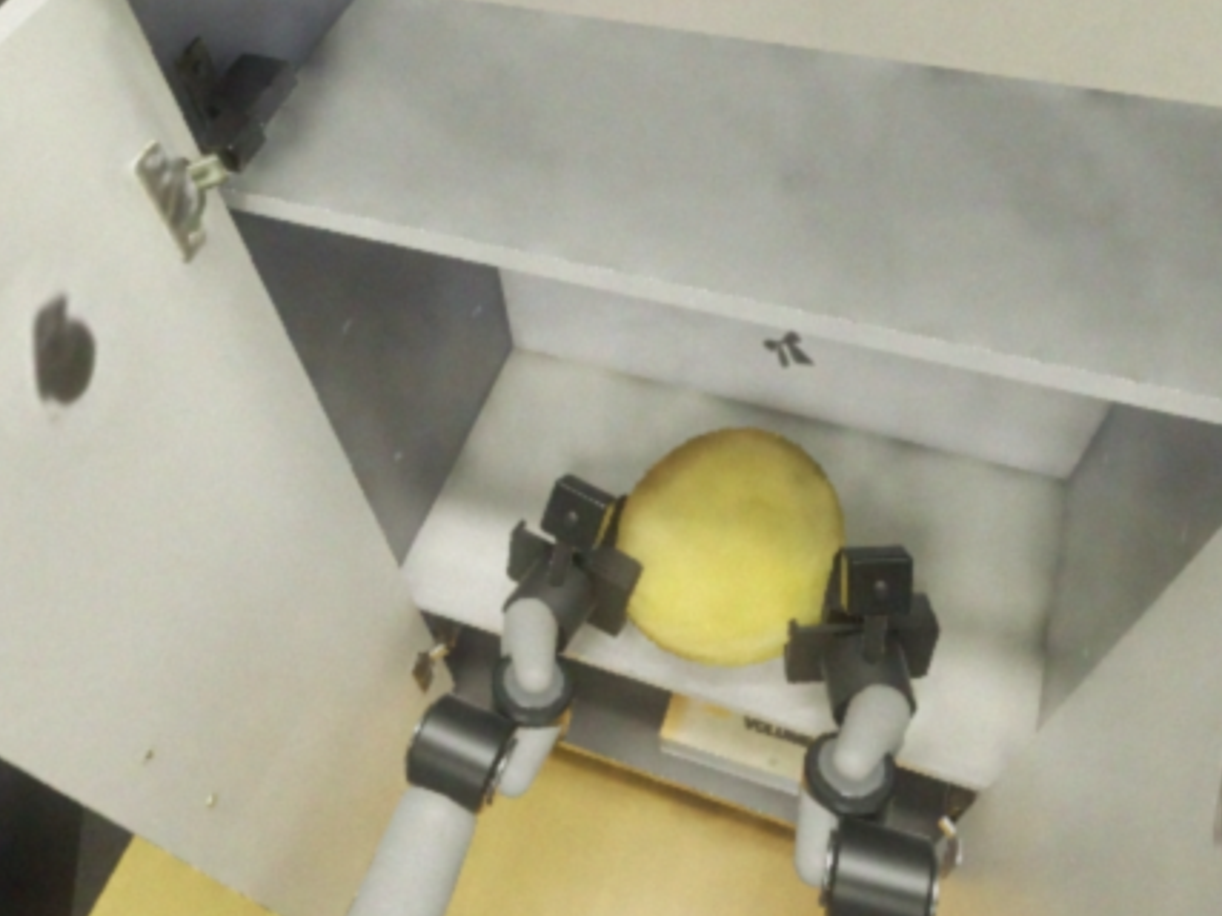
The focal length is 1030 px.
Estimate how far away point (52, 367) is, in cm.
43.5
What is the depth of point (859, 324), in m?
0.441
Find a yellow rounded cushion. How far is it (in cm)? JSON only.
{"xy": [708, 573], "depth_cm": 74.7}
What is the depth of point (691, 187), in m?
0.497
